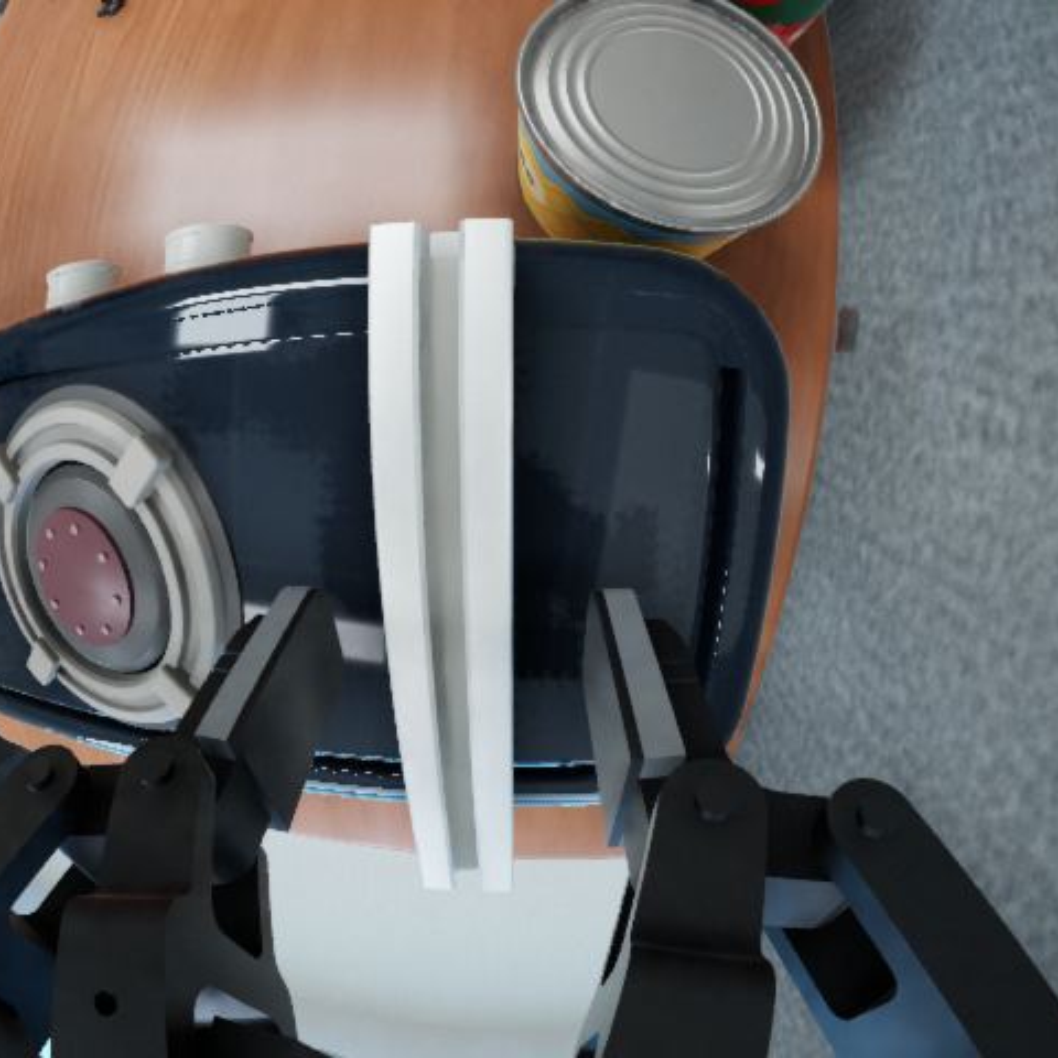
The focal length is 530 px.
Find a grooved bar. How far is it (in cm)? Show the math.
Pixel: (461, 655)
Opposite edges: (376, 554), (513, 554)
Apparent size = 513 - 376 = 137 px
Actual size ≈ 2.1 cm
Depth = focal length · actual size / apparent size = 530 · 2.1 / 137 = 8.1 cm
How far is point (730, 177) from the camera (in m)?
0.087
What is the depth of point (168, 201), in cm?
13.0
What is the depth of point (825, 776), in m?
0.130
